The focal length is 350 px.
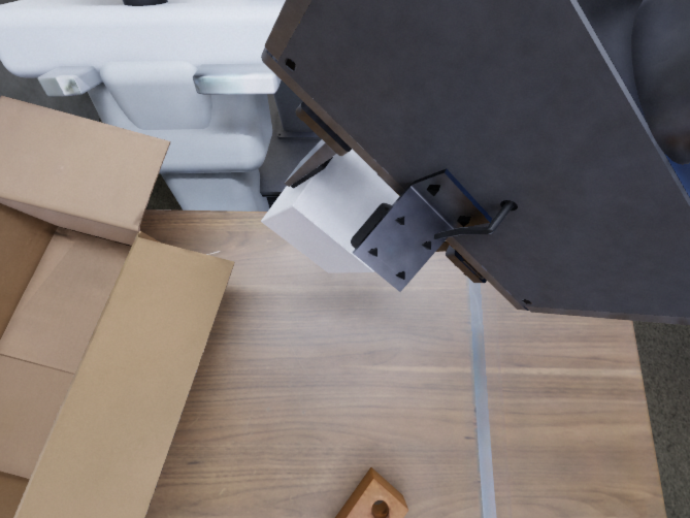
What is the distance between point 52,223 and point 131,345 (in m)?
0.282

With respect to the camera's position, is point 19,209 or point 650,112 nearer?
point 650,112

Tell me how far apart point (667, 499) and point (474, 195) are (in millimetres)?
1742

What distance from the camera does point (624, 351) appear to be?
470 mm

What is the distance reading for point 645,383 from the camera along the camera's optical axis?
1291mm

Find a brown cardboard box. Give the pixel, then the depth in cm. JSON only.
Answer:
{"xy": [29, 397], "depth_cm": 44.6}

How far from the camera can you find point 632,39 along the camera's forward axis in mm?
74

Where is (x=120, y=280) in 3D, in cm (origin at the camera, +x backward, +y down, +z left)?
(-35.0, 2.1, 22.6)

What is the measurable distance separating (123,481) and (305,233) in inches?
11.76

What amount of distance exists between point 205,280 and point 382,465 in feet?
1.023

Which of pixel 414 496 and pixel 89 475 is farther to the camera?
pixel 414 496

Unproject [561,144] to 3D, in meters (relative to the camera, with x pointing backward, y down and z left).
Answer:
(-0.089, -0.029, -0.055)

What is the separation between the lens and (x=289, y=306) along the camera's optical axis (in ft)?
1.575

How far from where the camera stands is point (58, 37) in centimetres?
57.3

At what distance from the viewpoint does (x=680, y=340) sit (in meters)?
1.328

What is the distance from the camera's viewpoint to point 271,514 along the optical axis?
0.423 meters

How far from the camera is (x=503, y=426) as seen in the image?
0.447 meters

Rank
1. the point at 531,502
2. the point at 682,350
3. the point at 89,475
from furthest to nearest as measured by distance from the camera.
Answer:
the point at 682,350 > the point at 531,502 > the point at 89,475
